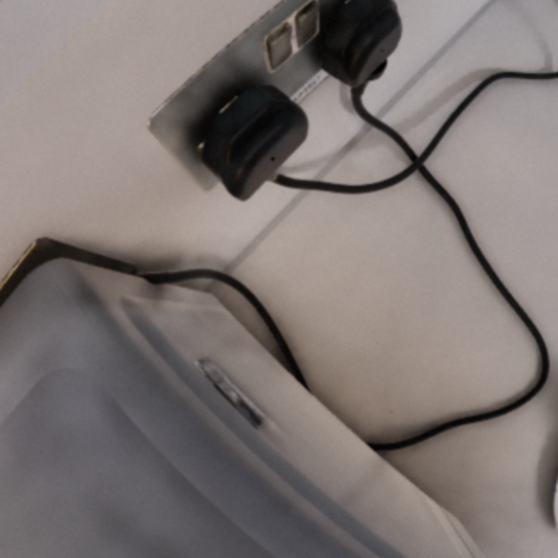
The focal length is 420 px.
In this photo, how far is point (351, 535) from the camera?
0.441ft

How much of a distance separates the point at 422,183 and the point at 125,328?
0.315m

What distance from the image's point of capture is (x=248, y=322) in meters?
0.374

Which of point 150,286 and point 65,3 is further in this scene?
point 150,286

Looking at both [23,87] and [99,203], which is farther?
[99,203]

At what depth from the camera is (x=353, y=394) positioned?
0.360m

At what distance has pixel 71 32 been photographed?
8.1 centimetres

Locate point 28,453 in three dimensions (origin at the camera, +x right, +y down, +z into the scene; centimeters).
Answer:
(-8.6, 6.4, 12.1)

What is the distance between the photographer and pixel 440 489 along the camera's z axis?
13.52 inches

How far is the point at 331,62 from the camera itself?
0.614ft

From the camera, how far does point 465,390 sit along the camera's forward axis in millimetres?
350

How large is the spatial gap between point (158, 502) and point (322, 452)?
0.102 metres

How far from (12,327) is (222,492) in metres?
0.088

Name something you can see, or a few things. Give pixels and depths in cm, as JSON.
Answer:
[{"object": "black power cord", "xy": [512, 407], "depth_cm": 33.6}, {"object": "socket", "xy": [204, 88], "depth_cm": 14.3}, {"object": "black plug", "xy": [258, 148], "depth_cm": 17.0}]

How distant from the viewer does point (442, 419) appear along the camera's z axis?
35.0 cm

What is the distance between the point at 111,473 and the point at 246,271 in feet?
0.891

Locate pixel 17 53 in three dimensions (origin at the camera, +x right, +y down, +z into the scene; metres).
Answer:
(-0.062, -0.049, 0.074)

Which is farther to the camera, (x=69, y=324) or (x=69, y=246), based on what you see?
(x=69, y=246)
